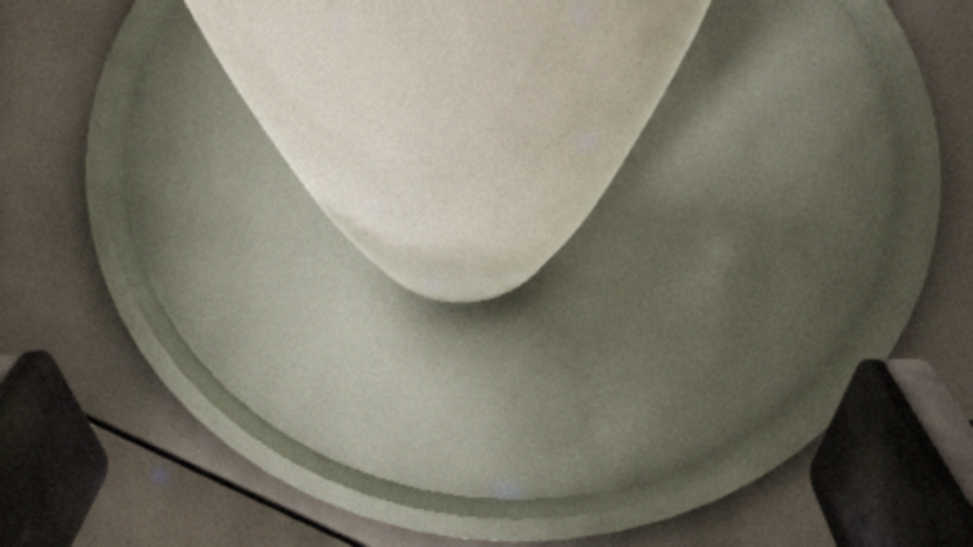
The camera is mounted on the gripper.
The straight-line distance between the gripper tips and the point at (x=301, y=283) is 0.080 meters.
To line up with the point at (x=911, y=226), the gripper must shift right.
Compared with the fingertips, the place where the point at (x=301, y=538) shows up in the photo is lower.
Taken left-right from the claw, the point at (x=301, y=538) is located 0.047 meters left.
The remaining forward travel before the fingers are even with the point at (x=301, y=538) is 0.036 meters.
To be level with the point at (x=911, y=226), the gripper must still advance 0.068 meters.
